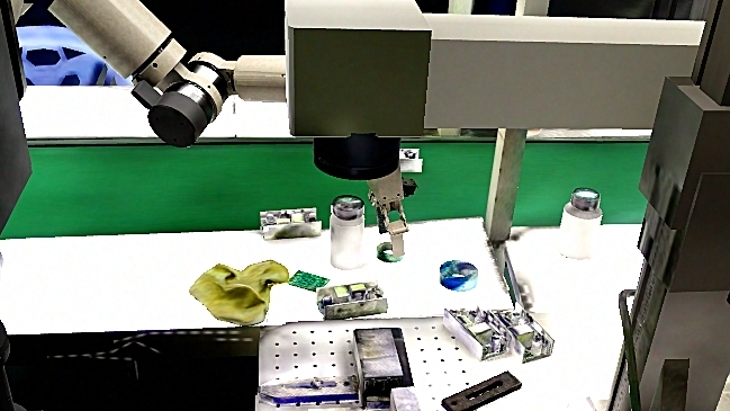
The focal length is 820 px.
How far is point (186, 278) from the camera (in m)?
1.314
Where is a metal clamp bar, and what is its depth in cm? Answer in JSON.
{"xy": [281, 393], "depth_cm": 105.8}
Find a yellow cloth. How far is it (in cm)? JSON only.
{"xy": [237, 303], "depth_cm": 125.6}
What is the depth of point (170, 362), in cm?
227.4
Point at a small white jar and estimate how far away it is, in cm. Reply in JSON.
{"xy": [580, 228], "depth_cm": 140.8}
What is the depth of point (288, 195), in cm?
158.7
